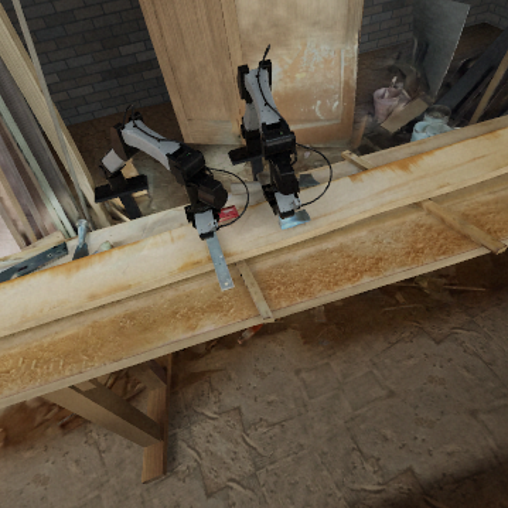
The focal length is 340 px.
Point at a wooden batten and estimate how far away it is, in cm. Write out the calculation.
Pixel: (436, 208)
Opposite edges: (420, 201), (503, 251)
Span in pixels = √((503 − 420)² + (251 − 201)²) = 97 px
Real span ≈ 28.5 cm
Depth = focal length × real span ÷ span in pixels = 340 × 28.5 ÷ 97 = 99.9 cm
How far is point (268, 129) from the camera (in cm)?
88.1
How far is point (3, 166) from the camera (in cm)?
175.6
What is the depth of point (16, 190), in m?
1.836
